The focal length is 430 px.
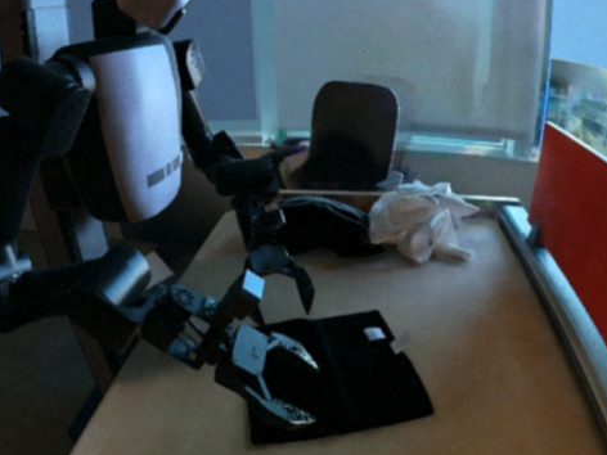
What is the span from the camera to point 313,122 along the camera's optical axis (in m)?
1.91

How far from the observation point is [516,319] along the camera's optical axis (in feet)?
2.90

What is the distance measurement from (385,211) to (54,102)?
94.5cm

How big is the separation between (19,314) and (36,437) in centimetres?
127.8

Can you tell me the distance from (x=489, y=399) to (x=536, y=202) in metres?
0.64

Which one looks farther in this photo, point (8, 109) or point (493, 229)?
point (493, 229)

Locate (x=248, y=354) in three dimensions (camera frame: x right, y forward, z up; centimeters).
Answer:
(-7.4, 55.6, -17.0)

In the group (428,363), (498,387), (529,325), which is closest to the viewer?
(498,387)

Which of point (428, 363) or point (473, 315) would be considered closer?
point (428, 363)

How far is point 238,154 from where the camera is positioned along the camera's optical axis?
112.0cm

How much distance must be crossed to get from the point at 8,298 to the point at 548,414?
3.026 feet

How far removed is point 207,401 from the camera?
28.27 inches

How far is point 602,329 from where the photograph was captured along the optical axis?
0.69 metres

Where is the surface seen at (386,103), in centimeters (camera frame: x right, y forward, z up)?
(33.8, 168.5, 51.0)

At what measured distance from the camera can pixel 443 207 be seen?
3.947ft

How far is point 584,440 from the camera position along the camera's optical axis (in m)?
0.57

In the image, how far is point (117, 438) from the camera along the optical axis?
2.067 ft
